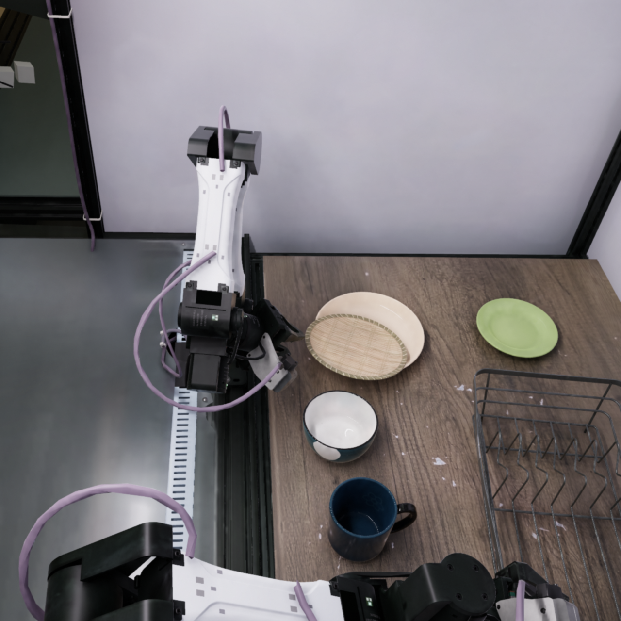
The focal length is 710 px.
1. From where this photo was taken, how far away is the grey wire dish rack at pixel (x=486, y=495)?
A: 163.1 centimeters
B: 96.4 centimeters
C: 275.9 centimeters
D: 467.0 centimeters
B
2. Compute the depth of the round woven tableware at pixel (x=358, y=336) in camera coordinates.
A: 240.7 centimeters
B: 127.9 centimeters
B
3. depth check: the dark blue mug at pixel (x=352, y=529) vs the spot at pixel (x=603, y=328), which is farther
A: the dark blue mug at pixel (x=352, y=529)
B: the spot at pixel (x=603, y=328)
B
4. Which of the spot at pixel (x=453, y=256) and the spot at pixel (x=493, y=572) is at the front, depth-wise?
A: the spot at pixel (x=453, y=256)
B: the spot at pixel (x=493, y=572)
B
